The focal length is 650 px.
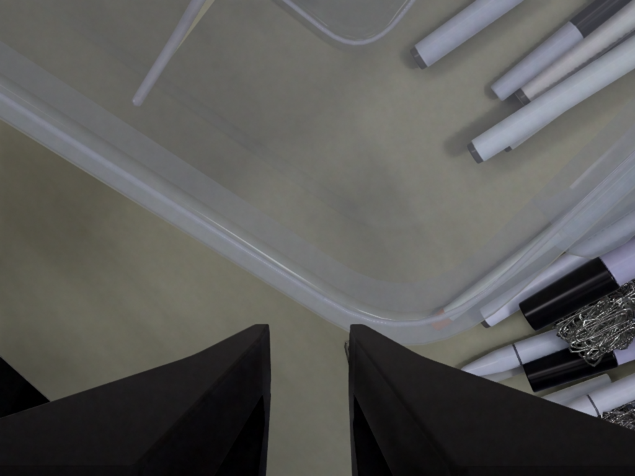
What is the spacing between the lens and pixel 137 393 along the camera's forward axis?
0.064m

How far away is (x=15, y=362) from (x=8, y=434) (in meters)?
0.344

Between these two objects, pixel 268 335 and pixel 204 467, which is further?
pixel 268 335

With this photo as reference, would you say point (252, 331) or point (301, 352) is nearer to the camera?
point (252, 331)

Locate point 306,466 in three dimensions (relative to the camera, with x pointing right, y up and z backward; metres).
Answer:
(-0.007, -0.140, -0.398)

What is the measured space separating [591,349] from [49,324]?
277mm

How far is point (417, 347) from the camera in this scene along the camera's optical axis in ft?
1.161

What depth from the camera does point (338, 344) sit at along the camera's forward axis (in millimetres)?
353

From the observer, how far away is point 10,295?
0.337 meters

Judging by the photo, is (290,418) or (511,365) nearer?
(511,365)

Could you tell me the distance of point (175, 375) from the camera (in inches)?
2.84

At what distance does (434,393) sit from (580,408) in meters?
0.320

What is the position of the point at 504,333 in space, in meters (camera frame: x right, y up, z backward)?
(0.101, -0.051, -0.349)

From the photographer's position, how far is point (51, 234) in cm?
31.9

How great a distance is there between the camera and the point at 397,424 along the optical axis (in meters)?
0.064

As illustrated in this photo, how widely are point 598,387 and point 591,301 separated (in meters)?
0.075

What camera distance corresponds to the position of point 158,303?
0.339m
